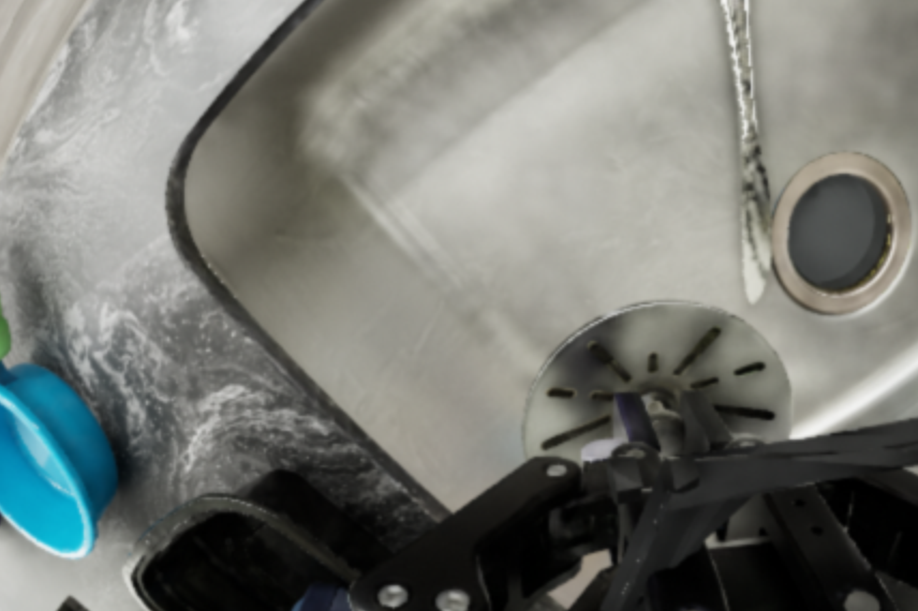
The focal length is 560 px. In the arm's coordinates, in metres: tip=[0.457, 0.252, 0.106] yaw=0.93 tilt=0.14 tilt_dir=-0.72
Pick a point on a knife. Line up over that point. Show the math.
Knife: at (734, 18)
Where the gripper would land: (604, 251)
Offset right in the image ~ 0.078 m
Offset up in the image ~ 0.147 m
Image right, in the arm's axes = (cos(yaw), sin(yaw)) = (cos(0.93), sin(0.93)) = (0.598, 0.802)
Image up, in the arm's axes = (-sin(yaw), cos(yaw)) = (-0.802, 0.598)
Move = offset right * image right + offset up * image up = 0.078 * (0.598, 0.802) + 0.147 * (-0.802, 0.598) = (-0.071, 0.150) m
New position = tip + move = (0.457, 0.252) + (-0.071, 0.150) = (0.386, 0.402) m
Distance to move = sqrt((-0.071)**2 + 0.150**2) = 0.166 m
Lined up to begin with (within 0.02 m)? 0.166 >= 0.02, so no
